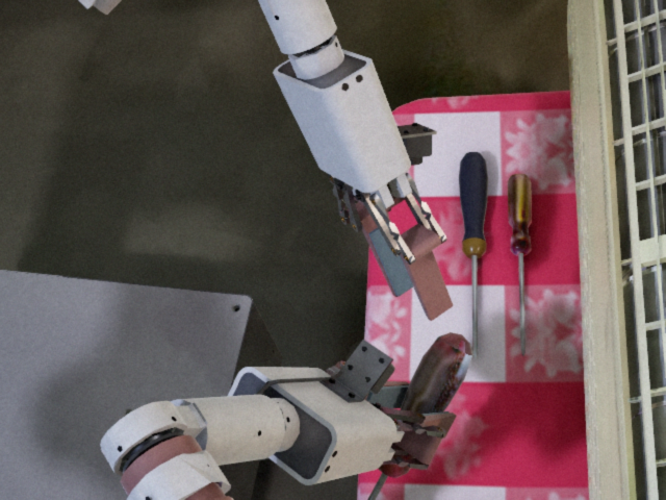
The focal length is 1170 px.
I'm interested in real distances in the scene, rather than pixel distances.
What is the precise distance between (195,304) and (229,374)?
0.12 m

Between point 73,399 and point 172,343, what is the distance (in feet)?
0.49

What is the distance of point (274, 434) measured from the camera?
708mm

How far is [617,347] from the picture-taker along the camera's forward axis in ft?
2.63

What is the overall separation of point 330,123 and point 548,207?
438mm

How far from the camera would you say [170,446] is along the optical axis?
614mm

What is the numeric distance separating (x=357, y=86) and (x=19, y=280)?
101.4 cm

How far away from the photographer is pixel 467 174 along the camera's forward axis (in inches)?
44.93

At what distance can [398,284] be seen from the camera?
88.8cm

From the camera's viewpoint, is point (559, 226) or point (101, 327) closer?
point (559, 226)

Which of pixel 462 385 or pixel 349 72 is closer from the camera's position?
pixel 349 72

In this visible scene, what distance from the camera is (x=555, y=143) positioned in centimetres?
117.4

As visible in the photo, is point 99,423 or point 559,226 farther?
point 99,423

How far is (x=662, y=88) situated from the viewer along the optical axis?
2.818ft

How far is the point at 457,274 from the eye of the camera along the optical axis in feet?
3.69

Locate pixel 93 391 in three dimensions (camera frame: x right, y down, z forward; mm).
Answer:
(-316, 186, 1540)

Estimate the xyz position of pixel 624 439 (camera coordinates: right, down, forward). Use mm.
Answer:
(193, 125, 771)
